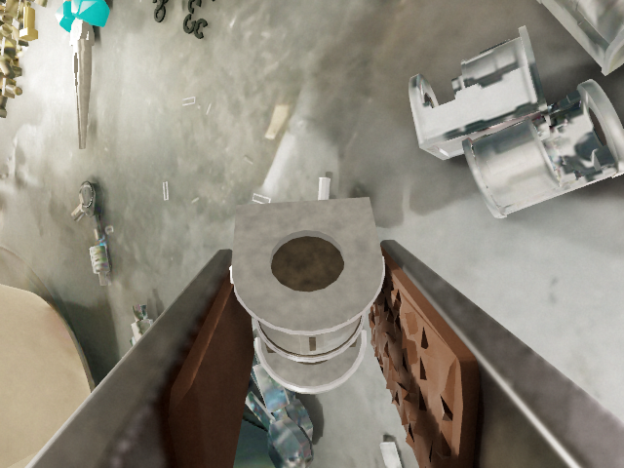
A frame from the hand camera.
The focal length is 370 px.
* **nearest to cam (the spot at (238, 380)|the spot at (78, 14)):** The spot at (238, 380)
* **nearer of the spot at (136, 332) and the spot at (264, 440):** The spot at (264, 440)
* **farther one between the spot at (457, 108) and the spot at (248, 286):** The spot at (457, 108)
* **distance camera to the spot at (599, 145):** 0.12 m
